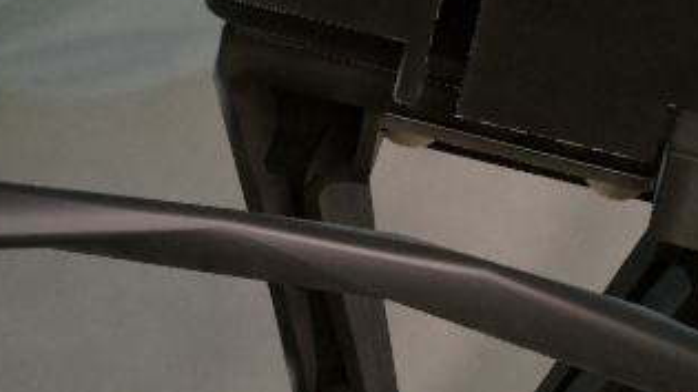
closest between point 180,85 and point 326,304 = point 326,304
point 131,67 observed depth = 66.7 cm
point 413,87 distance from viewpoint = 38.9 cm
